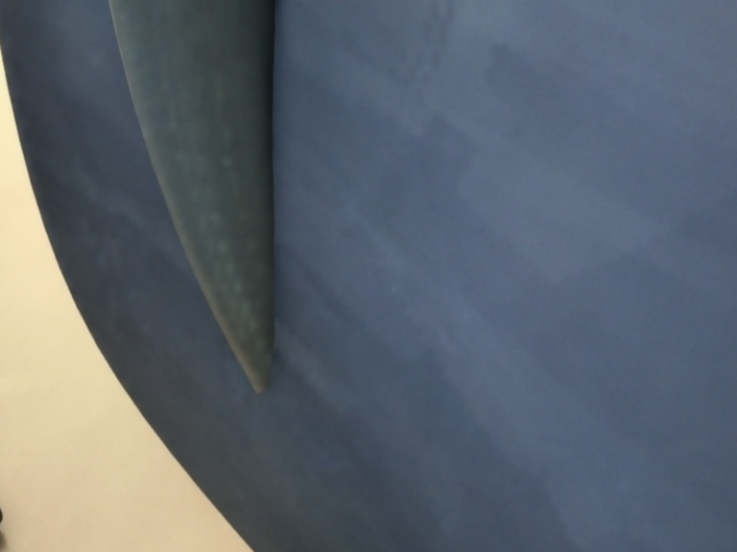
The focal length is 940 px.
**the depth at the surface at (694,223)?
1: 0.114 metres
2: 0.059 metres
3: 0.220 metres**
1: 0.114 metres

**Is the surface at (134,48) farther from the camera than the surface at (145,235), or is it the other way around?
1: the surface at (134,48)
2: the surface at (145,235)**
2: the surface at (145,235)

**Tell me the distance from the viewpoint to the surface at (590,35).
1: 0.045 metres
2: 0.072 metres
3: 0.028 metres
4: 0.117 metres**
4: 0.117 metres

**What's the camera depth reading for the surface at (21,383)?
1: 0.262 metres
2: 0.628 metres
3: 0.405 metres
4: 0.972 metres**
4: 0.972 metres

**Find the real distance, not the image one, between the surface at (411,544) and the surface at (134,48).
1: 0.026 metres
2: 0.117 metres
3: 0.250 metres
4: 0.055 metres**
2: 0.117 metres

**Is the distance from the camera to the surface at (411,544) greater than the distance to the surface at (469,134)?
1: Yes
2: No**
1: Yes

